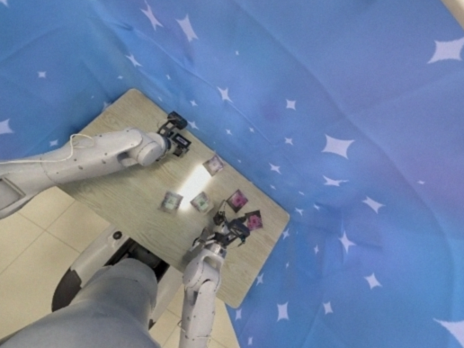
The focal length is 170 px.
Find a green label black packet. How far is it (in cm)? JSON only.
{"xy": [174, 204], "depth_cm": 73.2}
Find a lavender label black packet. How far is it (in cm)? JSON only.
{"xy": [214, 164], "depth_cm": 80.4}
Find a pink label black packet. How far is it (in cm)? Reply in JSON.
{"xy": [239, 200], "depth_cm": 81.3}
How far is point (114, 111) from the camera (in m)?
0.727
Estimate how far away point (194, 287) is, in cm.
46.8
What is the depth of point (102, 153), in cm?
40.3
